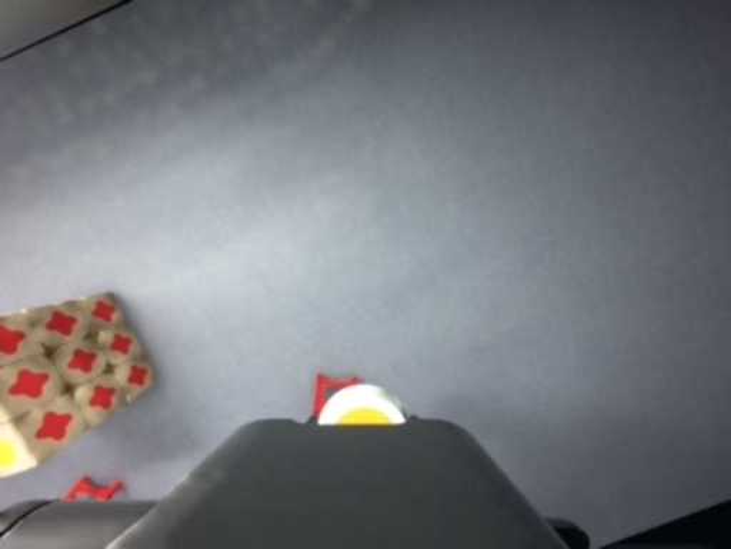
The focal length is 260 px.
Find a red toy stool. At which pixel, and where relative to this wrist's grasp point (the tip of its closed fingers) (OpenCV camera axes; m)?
[80,488], offset (-0.253, 0.110, 0.092)

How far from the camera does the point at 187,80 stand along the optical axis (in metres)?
0.20

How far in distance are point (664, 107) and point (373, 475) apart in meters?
0.32

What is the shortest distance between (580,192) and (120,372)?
0.39 meters

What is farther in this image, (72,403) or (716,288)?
(716,288)

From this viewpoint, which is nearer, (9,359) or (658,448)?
(9,359)

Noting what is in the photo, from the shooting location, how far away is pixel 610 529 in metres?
0.25

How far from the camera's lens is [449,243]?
214mm

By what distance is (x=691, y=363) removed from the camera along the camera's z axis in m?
0.23

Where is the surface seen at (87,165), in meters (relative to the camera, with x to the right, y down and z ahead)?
(-0.218, -0.086, 0.206)

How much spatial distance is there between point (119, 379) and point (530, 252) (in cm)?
33.9

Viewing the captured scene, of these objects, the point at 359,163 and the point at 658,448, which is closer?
the point at 359,163

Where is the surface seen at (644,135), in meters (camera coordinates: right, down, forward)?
(0.215, -0.107, 0.202)

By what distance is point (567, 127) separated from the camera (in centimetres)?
20.1

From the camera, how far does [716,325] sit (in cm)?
22.3

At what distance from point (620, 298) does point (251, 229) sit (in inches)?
12.27

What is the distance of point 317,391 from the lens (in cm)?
20.9

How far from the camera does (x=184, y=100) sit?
199 millimetres
